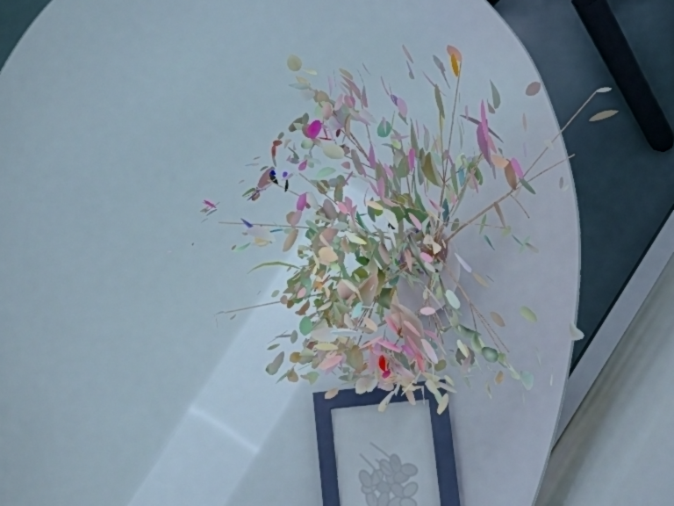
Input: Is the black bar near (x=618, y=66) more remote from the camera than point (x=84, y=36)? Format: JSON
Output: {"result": true}
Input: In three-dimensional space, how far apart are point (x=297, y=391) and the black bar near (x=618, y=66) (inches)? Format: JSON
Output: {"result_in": 36.0}
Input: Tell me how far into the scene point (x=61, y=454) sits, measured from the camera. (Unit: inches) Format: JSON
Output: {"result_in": 43.1}
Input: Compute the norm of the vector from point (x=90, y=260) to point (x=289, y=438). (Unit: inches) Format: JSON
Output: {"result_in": 9.5}
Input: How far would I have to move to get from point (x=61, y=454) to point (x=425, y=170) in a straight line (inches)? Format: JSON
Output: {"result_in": 16.2}
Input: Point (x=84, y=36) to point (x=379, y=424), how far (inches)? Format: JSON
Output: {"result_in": 18.0}
